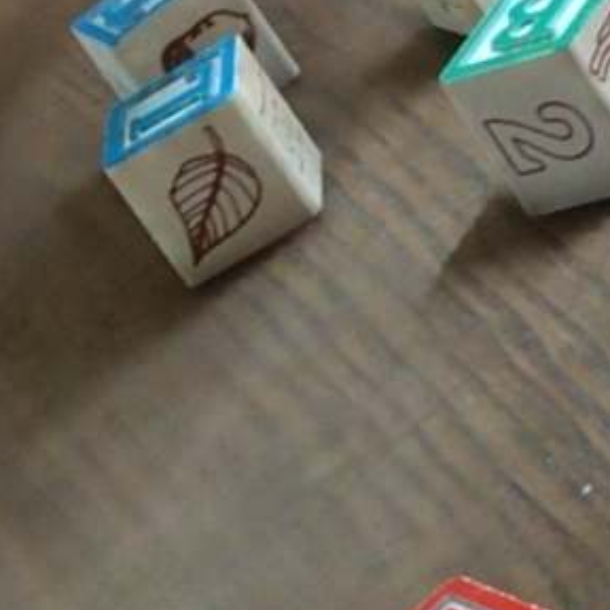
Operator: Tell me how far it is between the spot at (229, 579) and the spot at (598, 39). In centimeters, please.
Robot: 11.1 cm.
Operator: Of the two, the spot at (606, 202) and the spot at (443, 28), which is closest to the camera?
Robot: The spot at (606, 202).
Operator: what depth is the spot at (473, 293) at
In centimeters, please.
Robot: 67.3 cm.
